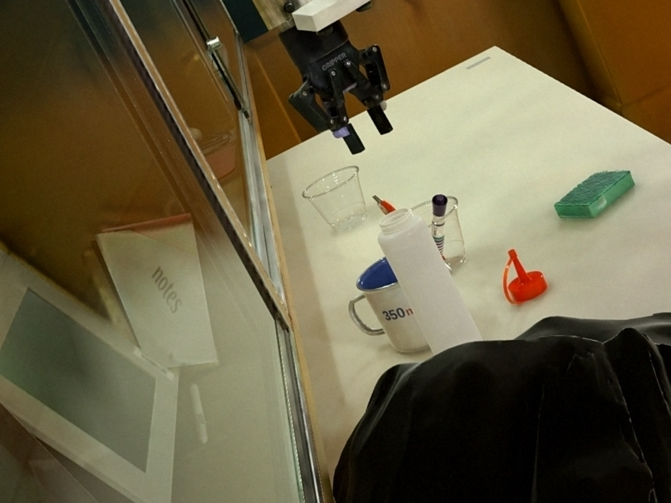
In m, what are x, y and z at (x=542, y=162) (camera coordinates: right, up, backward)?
(0.292, 0.126, -1.724)

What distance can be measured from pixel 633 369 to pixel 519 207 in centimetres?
70.8

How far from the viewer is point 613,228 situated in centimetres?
140.2

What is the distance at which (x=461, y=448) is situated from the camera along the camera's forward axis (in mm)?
863

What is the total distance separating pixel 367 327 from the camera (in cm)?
140.7

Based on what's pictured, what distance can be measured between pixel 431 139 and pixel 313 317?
0.612 metres

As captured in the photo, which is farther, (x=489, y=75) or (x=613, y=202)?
(x=489, y=75)

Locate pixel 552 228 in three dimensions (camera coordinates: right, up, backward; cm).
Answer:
(26.4, 2.7, -148.5)

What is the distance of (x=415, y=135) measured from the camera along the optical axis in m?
2.170

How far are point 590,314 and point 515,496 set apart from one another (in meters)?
0.425

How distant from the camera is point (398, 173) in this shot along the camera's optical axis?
200.7 cm

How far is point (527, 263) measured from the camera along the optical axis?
1.425 m

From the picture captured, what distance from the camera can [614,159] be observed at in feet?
5.252

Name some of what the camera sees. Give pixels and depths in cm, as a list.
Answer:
- orange plastic cap [537, 282]: 132.9 cm
- green sponge [597, 187]: 148.3 cm
- plastic cup [346, 195]: 182.7 cm
- white plastic bottle [414, 255]: 123.3 cm

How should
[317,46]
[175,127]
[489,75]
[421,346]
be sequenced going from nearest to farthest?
[175,127] < [421,346] < [317,46] < [489,75]

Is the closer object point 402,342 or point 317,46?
point 402,342

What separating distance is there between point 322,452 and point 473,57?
5.239 ft

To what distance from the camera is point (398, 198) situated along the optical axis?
74.03 inches
